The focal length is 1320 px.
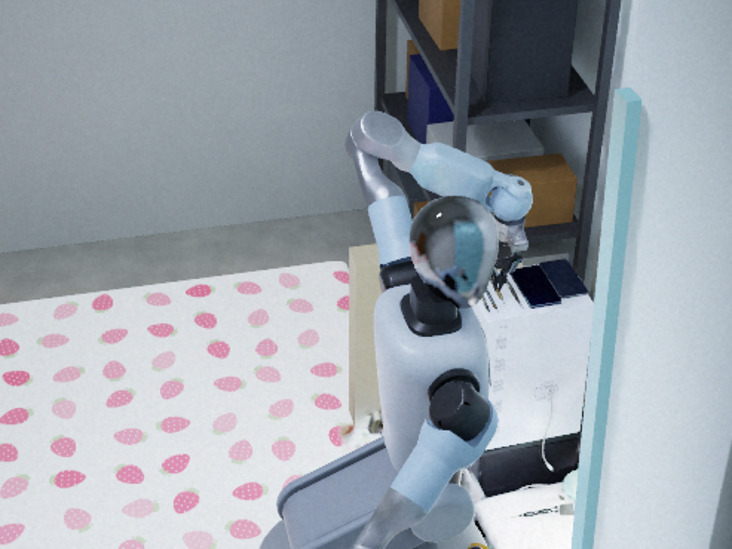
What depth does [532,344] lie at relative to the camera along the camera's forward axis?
3.216 metres

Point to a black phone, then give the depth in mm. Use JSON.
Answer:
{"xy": [535, 281], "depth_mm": 3253}

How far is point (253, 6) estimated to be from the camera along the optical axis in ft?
13.998

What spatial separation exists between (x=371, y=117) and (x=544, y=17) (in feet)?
2.587

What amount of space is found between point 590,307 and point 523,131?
3.088 feet

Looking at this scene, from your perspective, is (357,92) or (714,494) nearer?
(714,494)

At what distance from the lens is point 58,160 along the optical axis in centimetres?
445.0

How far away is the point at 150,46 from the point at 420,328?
81.22 inches

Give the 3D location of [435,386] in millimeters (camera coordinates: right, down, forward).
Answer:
(134, 215, 2536)

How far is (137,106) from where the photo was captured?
439.1 cm

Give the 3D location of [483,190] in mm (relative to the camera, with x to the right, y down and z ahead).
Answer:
(264, -189, 2953)

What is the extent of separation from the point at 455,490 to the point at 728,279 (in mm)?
1377

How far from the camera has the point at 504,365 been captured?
127.22 inches

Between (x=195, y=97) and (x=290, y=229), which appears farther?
(x=290, y=229)

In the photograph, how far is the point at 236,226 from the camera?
4.757 metres

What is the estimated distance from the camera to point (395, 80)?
455.3 centimetres

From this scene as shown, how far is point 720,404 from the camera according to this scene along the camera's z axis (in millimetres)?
1575

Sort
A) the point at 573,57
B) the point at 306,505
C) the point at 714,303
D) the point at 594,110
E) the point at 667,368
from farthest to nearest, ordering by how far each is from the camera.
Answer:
1. the point at 573,57
2. the point at 594,110
3. the point at 306,505
4. the point at 667,368
5. the point at 714,303
